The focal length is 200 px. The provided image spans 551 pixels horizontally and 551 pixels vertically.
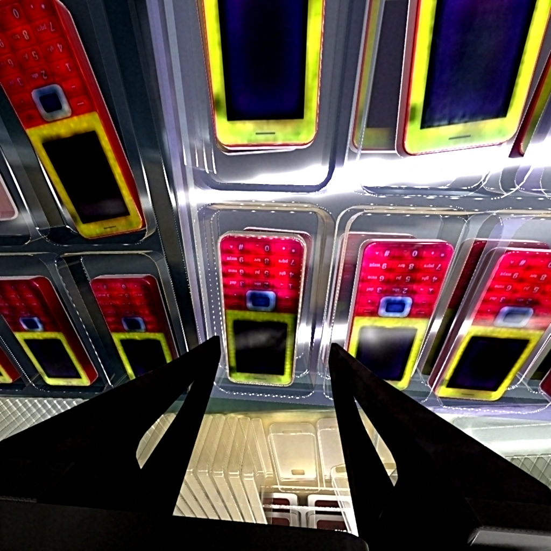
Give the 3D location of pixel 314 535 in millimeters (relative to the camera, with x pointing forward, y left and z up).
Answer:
(29, -6, -38)

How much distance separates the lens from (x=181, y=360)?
77mm

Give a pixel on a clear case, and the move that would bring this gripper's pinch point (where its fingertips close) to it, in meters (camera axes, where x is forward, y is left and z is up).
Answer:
(259, 458), offset (0.144, 0.021, -0.194)

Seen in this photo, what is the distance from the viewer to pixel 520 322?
13.2 cm

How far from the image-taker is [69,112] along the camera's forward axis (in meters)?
0.12

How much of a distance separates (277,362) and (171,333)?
105mm

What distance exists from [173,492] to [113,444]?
0.158 feet

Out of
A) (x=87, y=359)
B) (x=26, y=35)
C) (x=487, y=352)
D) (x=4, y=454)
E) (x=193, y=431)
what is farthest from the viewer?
(x=87, y=359)

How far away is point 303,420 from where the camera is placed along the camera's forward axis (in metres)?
0.23

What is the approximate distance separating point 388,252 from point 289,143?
0.271 ft

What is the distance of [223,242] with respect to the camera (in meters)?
0.12

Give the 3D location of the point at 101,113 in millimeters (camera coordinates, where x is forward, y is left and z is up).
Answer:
(120, 104, 97)

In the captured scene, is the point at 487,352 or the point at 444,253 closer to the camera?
the point at 444,253

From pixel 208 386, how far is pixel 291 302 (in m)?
0.07

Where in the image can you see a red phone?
(264, 281)

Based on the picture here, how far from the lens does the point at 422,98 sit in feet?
0.30

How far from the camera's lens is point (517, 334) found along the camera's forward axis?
13.6 centimetres

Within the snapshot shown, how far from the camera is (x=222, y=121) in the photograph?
0.10 m

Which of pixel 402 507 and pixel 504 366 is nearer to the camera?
pixel 402 507
